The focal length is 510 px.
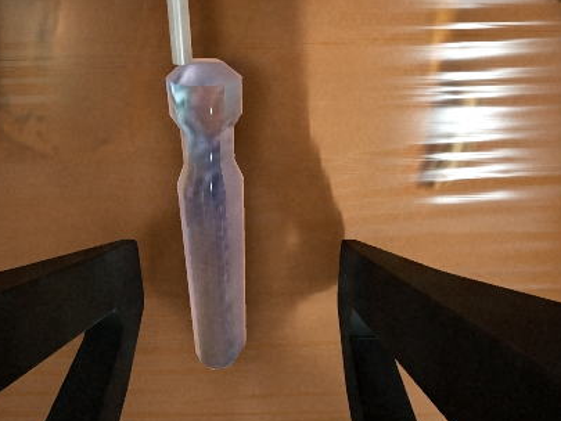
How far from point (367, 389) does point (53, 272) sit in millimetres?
48

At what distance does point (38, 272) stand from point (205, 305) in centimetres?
3.6

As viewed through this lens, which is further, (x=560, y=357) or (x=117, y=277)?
(x=117, y=277)

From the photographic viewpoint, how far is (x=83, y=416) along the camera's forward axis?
0.07m

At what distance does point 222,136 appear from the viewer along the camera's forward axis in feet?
0.26

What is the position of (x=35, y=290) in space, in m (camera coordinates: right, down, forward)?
(-0.027, 0.009, 0.055)

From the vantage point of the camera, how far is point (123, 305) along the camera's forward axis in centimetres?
8.5

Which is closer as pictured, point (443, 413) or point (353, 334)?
point (443, 413)

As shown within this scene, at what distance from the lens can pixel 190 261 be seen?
0.09 metres

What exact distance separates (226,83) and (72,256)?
0.03m

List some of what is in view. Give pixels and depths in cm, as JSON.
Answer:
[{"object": "purple clear handled screwdriver", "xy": [209, 265], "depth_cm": 8.7}]

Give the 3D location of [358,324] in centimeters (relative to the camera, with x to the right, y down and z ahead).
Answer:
(1.3, 1.9, 8.4)

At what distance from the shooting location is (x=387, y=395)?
76 mm

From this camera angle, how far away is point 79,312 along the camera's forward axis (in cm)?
6.6

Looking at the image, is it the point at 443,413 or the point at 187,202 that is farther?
the point at 187,202

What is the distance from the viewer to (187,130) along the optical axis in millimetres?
78

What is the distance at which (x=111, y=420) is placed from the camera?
0.08m
